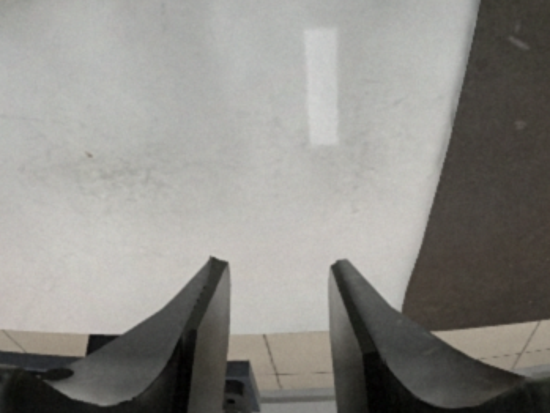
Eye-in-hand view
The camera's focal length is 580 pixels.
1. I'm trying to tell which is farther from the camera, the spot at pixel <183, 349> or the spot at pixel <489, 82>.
spot at pixel <489, 82>
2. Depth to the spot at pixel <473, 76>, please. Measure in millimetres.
174
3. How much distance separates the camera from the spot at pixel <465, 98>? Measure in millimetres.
182
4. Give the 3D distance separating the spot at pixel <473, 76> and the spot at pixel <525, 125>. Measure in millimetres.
34
